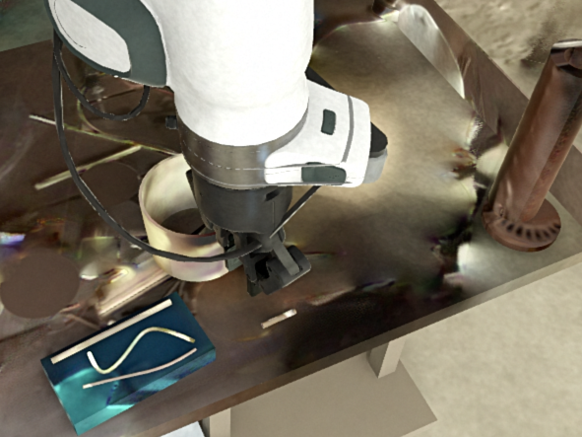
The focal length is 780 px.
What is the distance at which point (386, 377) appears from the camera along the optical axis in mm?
1395

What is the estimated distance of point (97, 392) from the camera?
2.194 ft

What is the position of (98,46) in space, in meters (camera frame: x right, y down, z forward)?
(-0.116, -0.103, 0.462)

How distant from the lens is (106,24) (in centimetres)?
43.6

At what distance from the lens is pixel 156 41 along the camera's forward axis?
44.0 centimetres

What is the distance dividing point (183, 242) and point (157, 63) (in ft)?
0.944

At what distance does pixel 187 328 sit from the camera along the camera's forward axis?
2.343 feet

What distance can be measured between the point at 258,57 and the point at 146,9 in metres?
0.070

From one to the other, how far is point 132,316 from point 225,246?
0.123 metres

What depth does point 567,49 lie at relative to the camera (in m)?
0.701

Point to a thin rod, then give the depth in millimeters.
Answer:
[125,324], 707 millimeters

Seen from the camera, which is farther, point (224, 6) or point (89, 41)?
point (89, 41)

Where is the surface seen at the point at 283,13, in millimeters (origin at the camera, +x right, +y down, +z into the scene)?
(-4, -109, 410)

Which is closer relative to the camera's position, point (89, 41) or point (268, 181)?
point (89, 41)

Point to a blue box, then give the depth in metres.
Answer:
(113, 393), 0.669 metres

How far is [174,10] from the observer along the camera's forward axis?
0.415 m

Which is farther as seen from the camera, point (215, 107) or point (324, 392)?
point (324, 392)

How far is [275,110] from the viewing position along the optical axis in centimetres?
47.0

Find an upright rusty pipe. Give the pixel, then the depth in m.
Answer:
(536,230), 0.836 m

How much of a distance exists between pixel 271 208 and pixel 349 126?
0.277 ft
